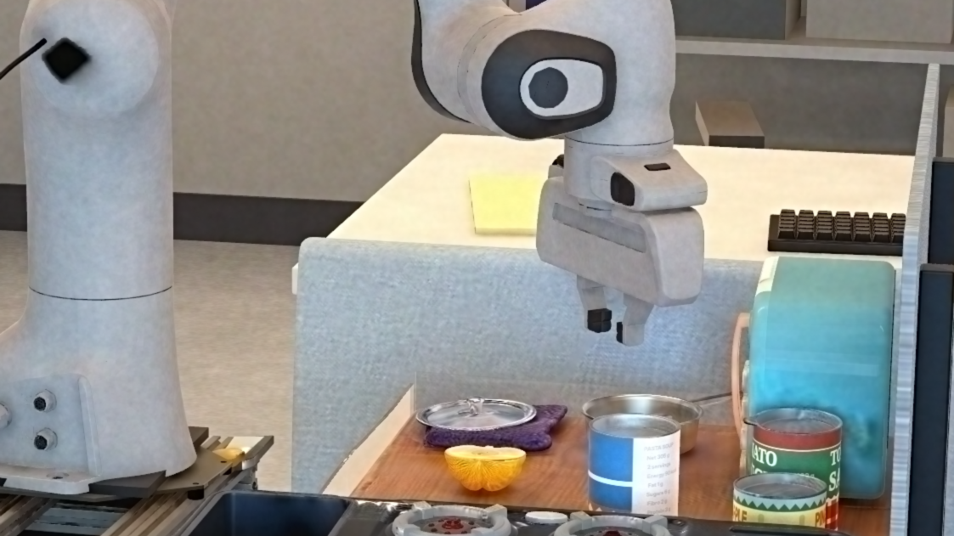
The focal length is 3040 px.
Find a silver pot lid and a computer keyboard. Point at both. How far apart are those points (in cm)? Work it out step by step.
Silver pot lid: at (480, 414), depth ≈ 248.9 cm
Computer keyboard: at (869, 234), depth ≈ 304.2 cm
Difference in the image plane ≈ 40.8 cm
Depth difference = 304.2 − 248.9 = 55.3 cm
Total distance = √(difference in the image plane² + depth difference²) = √(40.8² + 55.3²) = 68.7 cm
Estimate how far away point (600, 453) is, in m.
2.205
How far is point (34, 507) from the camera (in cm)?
233.2
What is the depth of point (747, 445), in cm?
229.8
